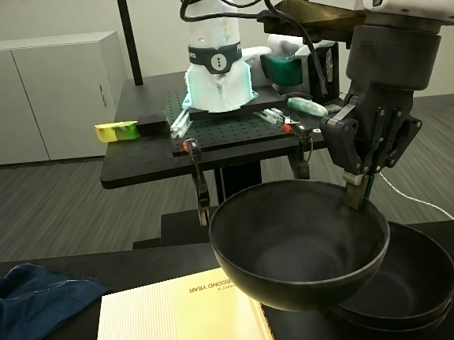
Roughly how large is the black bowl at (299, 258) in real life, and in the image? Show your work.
Real size ≈ 16.1 cm
Edge pixels: (212, 245), (387, 245)
Size in the image = 387 − 212 = 175 px
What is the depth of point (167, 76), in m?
1.36
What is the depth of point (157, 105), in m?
1.09
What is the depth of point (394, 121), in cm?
35.8
